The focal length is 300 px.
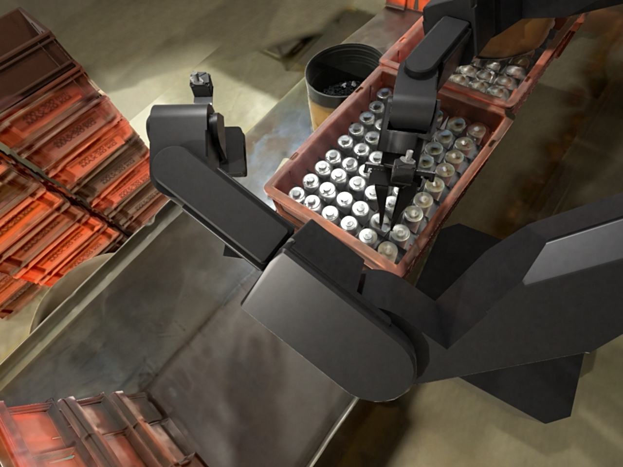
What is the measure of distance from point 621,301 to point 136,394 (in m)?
0.860

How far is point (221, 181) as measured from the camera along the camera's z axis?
288mm

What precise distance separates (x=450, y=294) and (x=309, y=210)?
28.5cm

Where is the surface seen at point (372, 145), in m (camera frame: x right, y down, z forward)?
(0.128, -0.187, 0.625)

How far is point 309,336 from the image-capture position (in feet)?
0.877

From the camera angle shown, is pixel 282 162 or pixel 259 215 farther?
pixel 282 162

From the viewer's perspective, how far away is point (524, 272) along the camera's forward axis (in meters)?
0.232

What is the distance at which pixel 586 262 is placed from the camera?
21.3 centimetres

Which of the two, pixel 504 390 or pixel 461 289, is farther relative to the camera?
pixel 504 390

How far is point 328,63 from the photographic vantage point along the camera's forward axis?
0.870m

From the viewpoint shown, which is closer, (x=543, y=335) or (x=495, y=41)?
(x=543, y=335)

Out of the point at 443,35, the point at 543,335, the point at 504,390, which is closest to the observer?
the point at 543,335

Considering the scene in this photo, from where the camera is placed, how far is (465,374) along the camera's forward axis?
0.260m

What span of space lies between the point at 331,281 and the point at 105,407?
64.9cm

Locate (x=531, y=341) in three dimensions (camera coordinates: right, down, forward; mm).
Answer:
(176, 86, 237)

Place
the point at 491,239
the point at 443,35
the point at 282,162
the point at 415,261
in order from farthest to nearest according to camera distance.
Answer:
the point at 491,239 > the point at 282,162 > the point at 415,261 > the point at 443,35

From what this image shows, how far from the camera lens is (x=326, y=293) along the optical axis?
250 millimetres

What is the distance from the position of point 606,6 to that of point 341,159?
18.44 inches

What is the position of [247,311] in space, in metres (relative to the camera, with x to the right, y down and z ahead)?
(-0.060, 0.073, 0.278)

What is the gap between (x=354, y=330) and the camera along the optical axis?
0.253m

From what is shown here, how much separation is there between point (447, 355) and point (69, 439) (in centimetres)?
61.2

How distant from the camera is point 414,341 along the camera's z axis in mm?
264

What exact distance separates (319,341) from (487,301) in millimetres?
149
